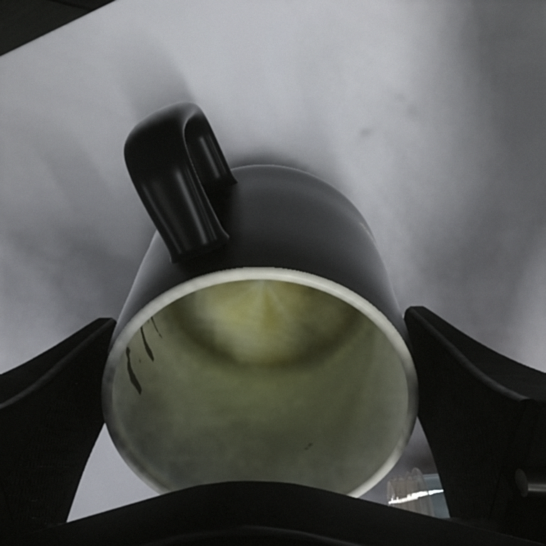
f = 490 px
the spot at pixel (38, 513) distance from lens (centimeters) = 10
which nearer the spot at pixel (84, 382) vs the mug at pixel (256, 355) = spot at pixel (84, 382)
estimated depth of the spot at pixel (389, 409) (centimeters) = 15
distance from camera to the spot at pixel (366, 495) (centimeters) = 28
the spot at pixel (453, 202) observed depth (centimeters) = 21
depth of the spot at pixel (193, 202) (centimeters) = 11
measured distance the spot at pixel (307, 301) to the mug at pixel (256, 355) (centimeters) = 3
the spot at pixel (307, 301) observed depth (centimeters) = 20
